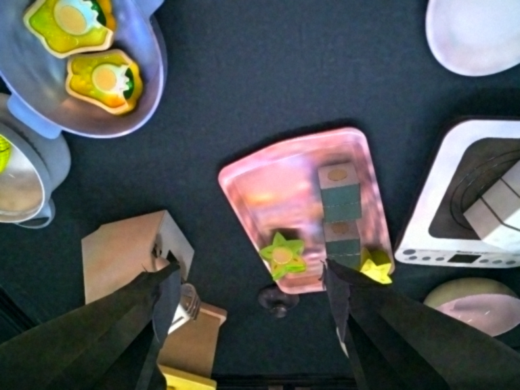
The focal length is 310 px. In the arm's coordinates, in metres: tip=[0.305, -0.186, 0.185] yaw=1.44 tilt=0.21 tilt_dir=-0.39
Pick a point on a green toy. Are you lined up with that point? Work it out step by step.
Green toy: pixel (284, 261)
Going straight down, the gripper lands at: (267, 101)
Offset right in the picture ≈ 0.023 m
Offset up in the picture ≈ -0.161 m
Picture right, in the arm's axes = (cos(yaw), sin(yaw)) = (cos(1.44), sin(1.44)) = (0.130, 0.991)
Picture up, in the arm's axes = (-sin(yaw), cos(yaw)) = (-0.991, 0.130)
Move = offset right × picture right + offset up × picture up = 0.023 × (0.130, 0.991) + (-0.161) × (-0.991, 0.130) = (0.163, 0.002) m
New position = tip + move = (0.305, -0.186) + (0.163, 0.002) = (0.468, -0.184) m
Distance to move = √(0.163² + 0.002²) = 0.163 m
Lined up (within 0.02 m)? 0.163 ≥ 0.02, so no
